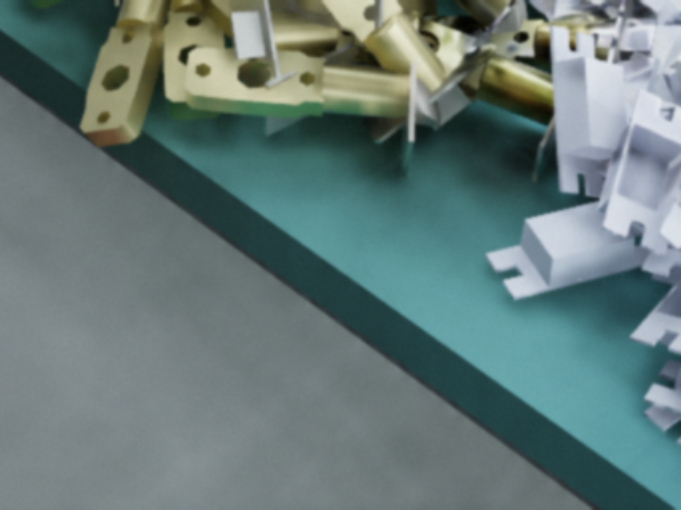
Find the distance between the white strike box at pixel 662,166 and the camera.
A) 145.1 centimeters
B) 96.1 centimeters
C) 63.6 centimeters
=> C
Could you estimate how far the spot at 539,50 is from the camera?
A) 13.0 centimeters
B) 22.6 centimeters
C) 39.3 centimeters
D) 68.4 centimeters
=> D
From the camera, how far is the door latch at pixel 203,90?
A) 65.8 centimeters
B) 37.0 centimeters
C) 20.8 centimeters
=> A
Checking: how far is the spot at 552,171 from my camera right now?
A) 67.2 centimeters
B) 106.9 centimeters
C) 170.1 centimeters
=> A
